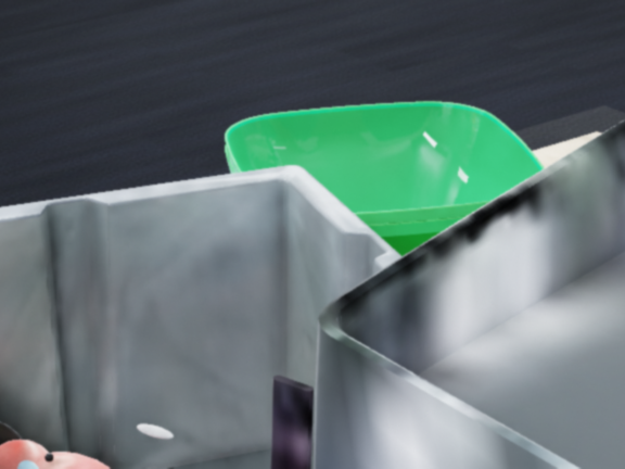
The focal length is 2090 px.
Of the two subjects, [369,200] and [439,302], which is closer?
[439,302]

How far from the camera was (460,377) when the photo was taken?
2.454 ft

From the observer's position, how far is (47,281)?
1094 mm

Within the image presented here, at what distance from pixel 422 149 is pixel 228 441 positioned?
0.382 meters

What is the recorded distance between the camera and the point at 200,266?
3.687 feet

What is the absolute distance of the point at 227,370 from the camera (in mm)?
1150

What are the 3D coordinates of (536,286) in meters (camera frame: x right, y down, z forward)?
(0.086, 0.020, 0.800)

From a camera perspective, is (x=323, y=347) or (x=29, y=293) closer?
(x=323, y=347)

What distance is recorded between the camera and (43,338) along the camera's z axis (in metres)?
1.102

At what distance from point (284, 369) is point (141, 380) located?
0.269 ft

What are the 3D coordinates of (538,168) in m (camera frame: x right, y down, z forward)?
(0.148, -0.043, 1.365)

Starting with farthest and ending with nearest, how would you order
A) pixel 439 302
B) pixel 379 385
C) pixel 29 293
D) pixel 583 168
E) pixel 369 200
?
pixel 369 200 > pixel 29 293 > pixel 583 168 > pixel 439 302 > pixel 379 385

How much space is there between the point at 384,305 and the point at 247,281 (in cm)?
40.7

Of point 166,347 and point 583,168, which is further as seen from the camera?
point 166,347

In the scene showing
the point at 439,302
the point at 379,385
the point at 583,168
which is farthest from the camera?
the point at 583,168

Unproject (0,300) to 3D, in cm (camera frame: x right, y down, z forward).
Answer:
(-16.2, 3.4, 108.6)

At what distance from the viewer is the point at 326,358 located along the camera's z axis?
0.701 m

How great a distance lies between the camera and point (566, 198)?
2.676 feet

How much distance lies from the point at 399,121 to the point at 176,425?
40.3 cm

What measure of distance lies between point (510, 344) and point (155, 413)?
40.9 centimetres

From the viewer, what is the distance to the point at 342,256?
106.3 cm

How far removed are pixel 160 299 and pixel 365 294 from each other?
0.408 m

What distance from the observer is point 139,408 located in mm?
1136
